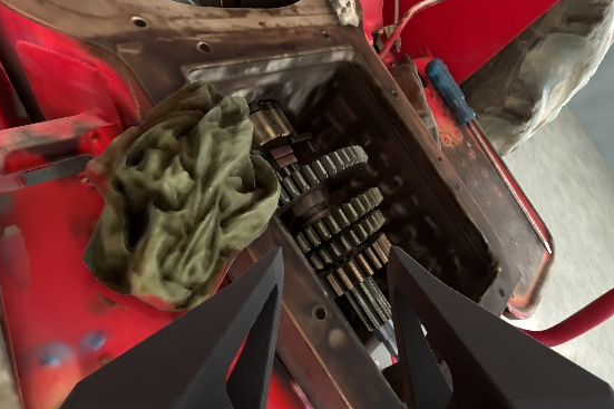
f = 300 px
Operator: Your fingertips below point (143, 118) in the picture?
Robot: Yes.
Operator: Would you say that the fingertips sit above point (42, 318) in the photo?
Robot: Yes.
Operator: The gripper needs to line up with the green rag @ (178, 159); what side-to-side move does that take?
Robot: 9cm to the left.
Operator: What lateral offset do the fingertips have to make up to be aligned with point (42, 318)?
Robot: 18cm to the left.
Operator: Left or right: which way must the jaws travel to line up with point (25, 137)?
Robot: Left.
